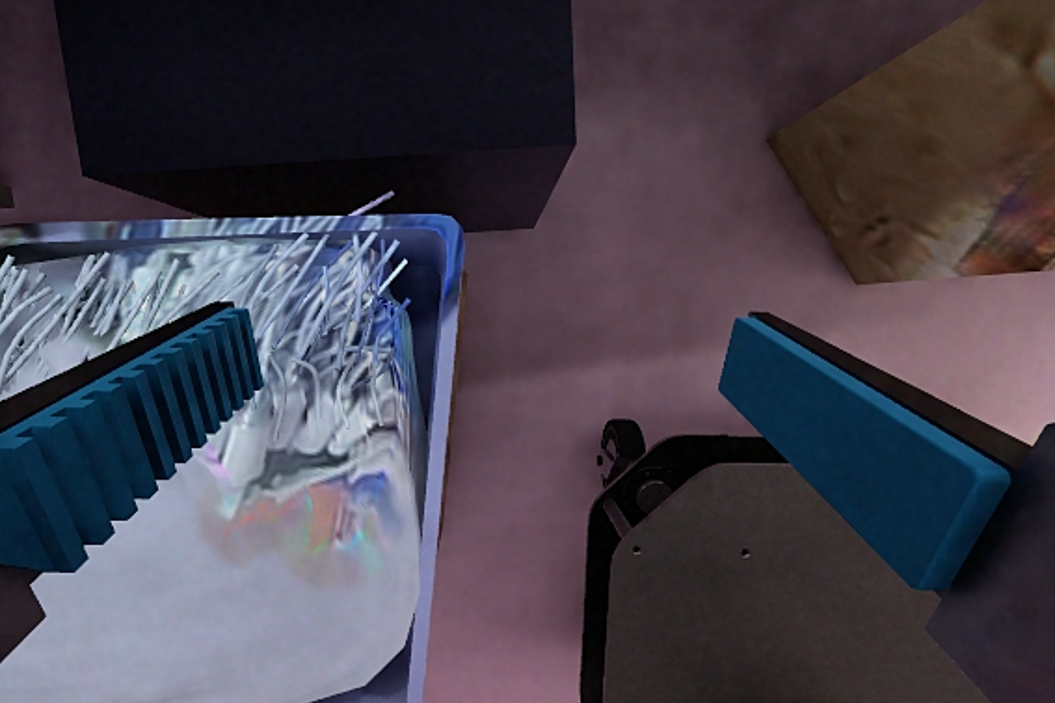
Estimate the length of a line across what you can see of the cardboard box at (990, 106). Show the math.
Real span ≈ 36.5 cm
Edge pixels: (982, 1), (1003, 273)
Span in pixels = √((1003 − 982)² + (273 − 1)²) = 273 px
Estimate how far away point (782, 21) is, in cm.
88.5
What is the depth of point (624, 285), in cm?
94.7
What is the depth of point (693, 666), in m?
0.62
